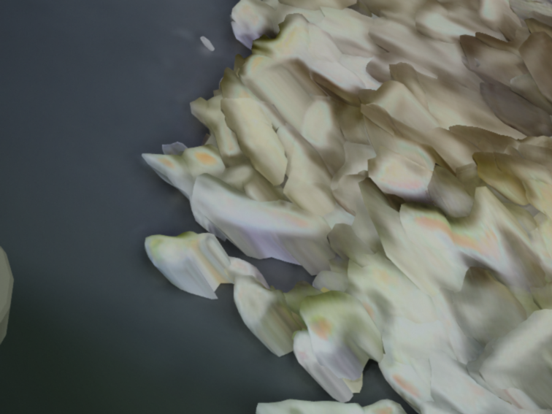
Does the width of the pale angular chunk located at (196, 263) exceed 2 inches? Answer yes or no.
No.
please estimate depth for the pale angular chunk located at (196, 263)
Approx. 37.0 inches.
